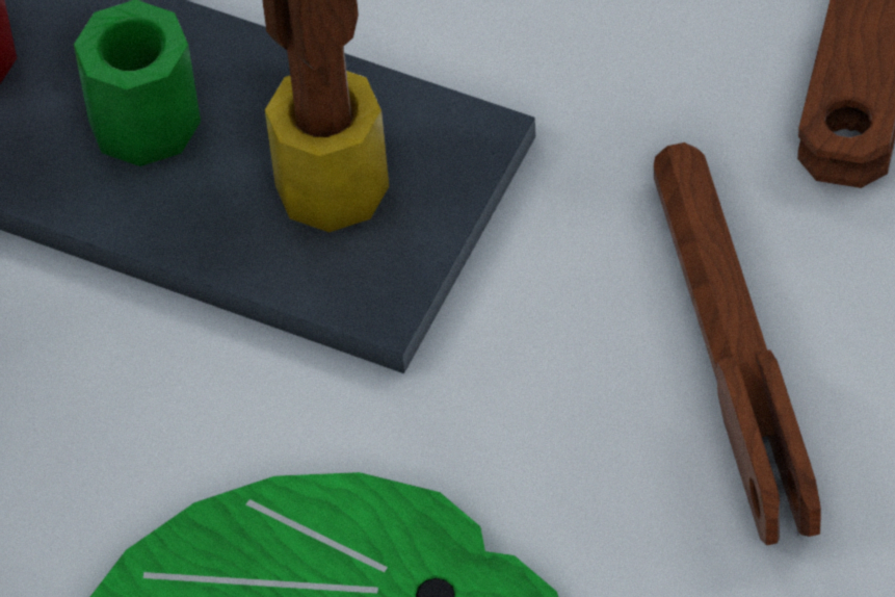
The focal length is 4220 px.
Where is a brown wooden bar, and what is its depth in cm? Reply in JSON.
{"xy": [710, 275], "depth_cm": 124.7}
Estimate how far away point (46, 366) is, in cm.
125.9
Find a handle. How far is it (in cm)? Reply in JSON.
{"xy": [867, 30], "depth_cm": 129.9}
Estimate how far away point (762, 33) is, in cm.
132.1
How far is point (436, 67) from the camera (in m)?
1.318
